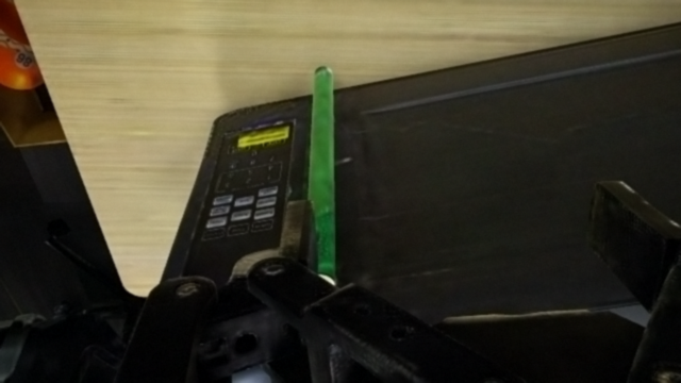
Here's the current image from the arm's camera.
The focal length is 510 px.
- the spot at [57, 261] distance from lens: 1.80 m
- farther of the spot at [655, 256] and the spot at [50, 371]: the spot at [50, 371]
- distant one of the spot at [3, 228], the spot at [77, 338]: the spot at [3, 228]
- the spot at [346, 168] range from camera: 0.33 m
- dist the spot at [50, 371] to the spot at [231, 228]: 1.54 m
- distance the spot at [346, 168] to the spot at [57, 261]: 1.79 m
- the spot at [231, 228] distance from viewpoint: 0.31 m
